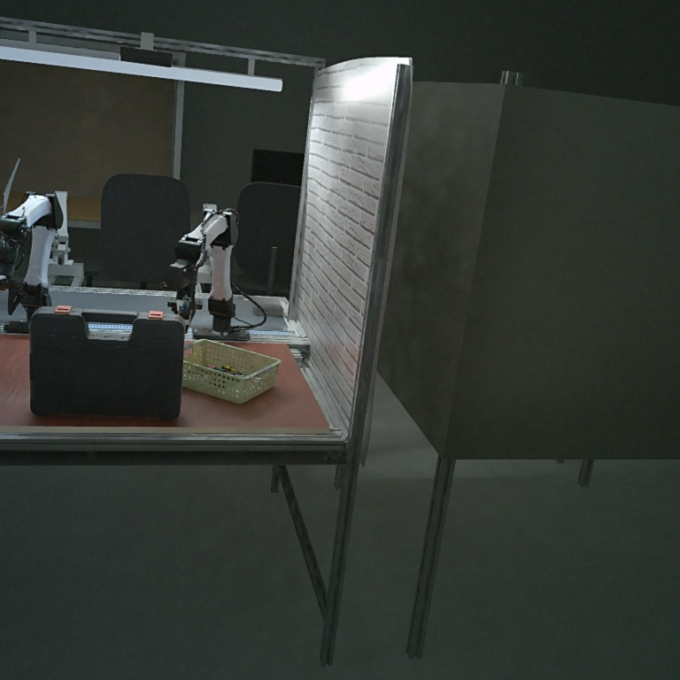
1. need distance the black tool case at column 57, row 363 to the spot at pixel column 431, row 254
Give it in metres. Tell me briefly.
Straight line: 1.1 m.
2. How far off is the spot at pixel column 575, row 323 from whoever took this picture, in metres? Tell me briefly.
2.1 m or so.
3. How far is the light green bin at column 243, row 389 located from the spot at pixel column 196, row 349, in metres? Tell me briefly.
~0.3 m
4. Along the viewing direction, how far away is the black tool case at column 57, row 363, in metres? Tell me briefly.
About 1.9 m from the camera.
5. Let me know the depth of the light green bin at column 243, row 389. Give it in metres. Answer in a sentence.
I'd estimate 2.2 m.
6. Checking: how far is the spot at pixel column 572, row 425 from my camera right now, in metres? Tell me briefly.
Roughly 2.2 m from the viewpoint.
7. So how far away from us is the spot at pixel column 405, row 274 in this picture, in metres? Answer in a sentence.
It's roughly 2.5 m from the lens.
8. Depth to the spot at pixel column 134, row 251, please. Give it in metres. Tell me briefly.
About 4.0 m.
